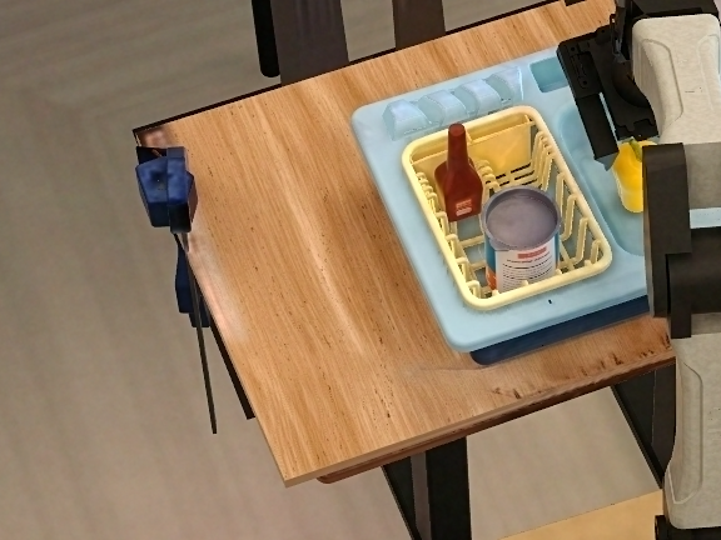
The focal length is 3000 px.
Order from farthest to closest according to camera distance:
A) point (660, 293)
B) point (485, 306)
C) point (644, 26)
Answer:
point (485, 306)
point (644, 26)
point (660, 293)

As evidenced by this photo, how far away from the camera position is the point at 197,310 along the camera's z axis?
8.784ft

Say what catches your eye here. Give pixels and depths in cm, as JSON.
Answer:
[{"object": "yellow dish rack", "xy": [493, 138], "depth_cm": 257.3}, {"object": "brown bottle", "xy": [457, 196], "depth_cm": 253.5}, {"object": "blue clamp", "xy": [160, 204], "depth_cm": 257.6}]

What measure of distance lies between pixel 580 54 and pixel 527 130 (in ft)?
0.412

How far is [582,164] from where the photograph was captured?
8.608 ft

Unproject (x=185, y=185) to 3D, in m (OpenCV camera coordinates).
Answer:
(-0.150, -0.073, 2.580)

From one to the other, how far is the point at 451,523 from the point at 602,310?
2.040ft

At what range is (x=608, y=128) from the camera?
8.122ft

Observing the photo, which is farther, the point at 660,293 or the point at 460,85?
the point at 460,85

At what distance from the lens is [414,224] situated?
2.528 m

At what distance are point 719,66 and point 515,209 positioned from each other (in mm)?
292

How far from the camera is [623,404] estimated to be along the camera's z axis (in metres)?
3.270

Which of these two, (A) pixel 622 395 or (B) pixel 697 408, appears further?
(A) pixel 622 395

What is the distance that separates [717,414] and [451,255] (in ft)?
1.225

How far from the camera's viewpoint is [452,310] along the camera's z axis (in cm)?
247.6

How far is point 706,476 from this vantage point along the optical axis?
7.334 feet

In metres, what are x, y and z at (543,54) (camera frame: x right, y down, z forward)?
(0.160, -0.189, 2.627)

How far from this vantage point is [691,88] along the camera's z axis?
218.2 centimetres
